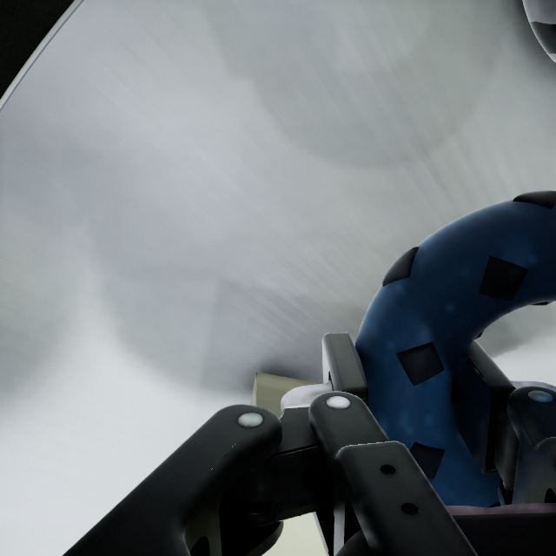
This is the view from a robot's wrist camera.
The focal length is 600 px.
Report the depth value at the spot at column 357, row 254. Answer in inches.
Close to 10.4 in.
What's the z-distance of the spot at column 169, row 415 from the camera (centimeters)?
It's 28.6 cm away.
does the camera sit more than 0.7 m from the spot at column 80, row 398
no
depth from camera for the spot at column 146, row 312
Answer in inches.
Roughly 10.6 in from the viewpoint.
